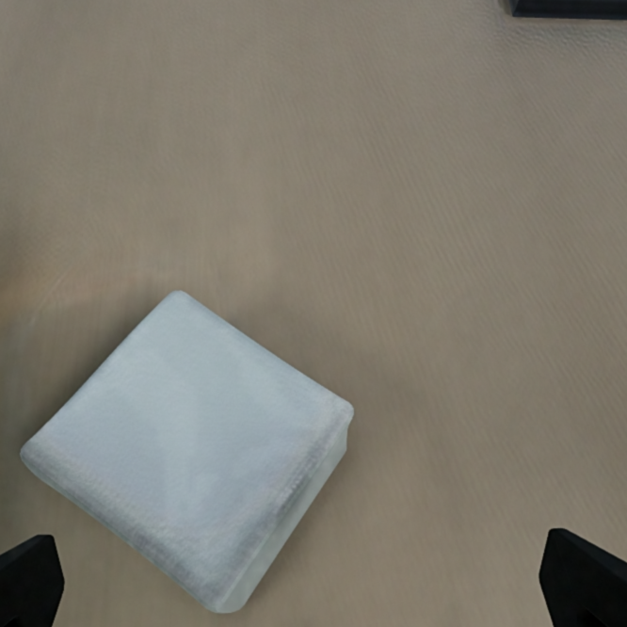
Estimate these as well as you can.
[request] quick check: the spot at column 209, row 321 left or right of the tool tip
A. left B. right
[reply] A.
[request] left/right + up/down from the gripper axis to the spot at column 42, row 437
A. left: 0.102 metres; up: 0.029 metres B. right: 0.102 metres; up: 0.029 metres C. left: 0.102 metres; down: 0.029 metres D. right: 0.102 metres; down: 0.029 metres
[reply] C.
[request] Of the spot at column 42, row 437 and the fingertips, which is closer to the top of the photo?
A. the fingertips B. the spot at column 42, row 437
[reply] B.
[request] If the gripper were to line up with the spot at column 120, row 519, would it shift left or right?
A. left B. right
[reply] A.
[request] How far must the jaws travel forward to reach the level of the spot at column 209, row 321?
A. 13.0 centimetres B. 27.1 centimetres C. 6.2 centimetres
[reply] A.
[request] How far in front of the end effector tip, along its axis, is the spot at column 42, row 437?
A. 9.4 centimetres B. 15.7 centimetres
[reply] A.
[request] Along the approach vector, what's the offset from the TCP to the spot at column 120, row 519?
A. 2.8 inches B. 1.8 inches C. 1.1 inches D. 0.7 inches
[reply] A.
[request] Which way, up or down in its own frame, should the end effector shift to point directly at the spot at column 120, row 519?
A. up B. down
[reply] B.
